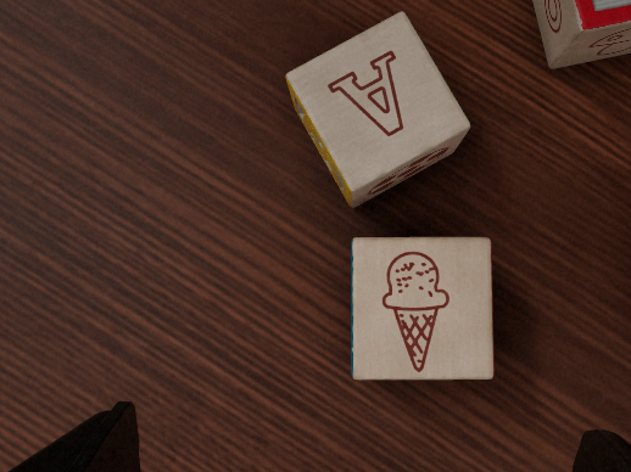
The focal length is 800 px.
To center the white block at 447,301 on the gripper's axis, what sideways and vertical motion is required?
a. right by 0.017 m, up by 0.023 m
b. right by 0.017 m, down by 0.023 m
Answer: b.
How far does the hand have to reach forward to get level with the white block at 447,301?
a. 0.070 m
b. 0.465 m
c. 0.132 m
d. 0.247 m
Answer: a.
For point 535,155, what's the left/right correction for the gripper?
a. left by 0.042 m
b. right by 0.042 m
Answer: b.
